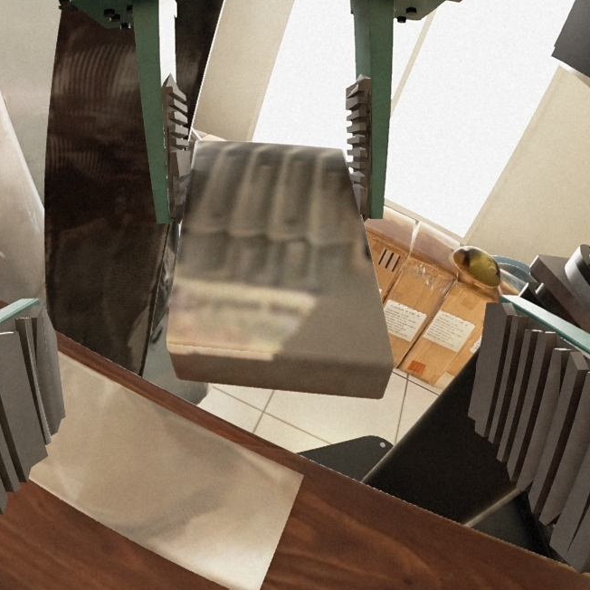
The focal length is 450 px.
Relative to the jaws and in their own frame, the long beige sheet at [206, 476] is 4.3 cm left, 15.7 cm down and 17.1 cm forward.
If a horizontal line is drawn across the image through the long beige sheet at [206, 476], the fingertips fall above it.
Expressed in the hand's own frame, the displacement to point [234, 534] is 2.2 cm left, 17.9 cm down and 13.8 cm forward.
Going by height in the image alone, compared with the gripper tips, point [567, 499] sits lower.
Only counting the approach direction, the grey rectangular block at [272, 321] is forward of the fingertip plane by 3.6 cm.
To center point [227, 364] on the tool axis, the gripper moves 1.1 cm left and 1.5 cm down.
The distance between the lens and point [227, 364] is 11.4 cm.
